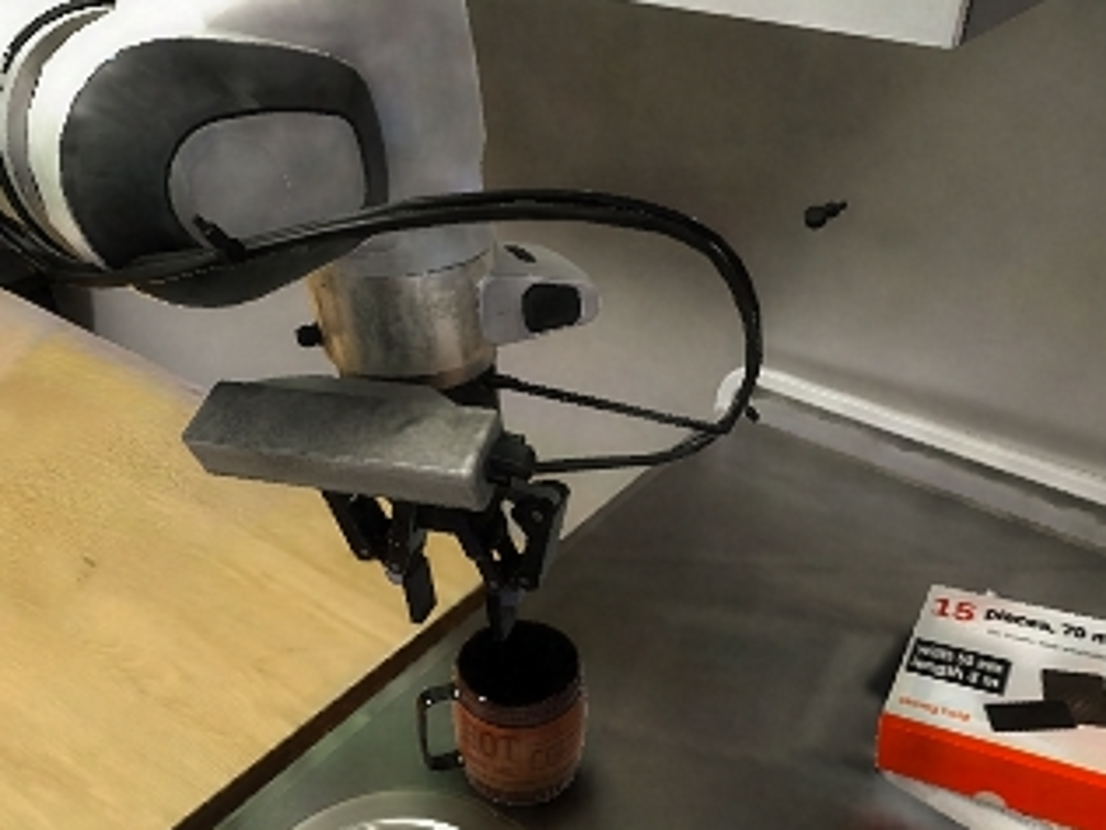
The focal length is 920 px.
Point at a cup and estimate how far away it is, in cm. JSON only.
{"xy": [530, 684], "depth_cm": 71.7}
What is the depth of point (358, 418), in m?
0.377
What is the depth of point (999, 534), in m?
0.964
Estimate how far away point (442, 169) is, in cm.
37.0
